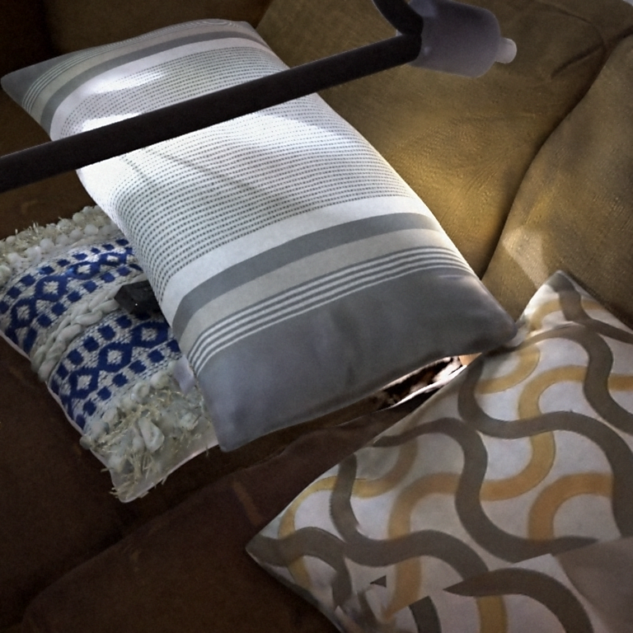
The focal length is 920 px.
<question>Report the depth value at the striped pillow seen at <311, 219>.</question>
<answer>About 94.3 cm.</answer>
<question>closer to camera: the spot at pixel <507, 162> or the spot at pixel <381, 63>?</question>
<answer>The spot at pixel <381, 63>.</answer>
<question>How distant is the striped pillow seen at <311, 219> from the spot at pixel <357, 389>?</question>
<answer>About 18.2 cm.</answer>
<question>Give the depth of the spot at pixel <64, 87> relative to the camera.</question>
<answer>About 110.6 cm.</answer>
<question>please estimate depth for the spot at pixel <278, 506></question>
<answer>About 98.2 cm.</answer>
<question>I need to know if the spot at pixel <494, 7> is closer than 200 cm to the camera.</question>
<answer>Yes.</answer>
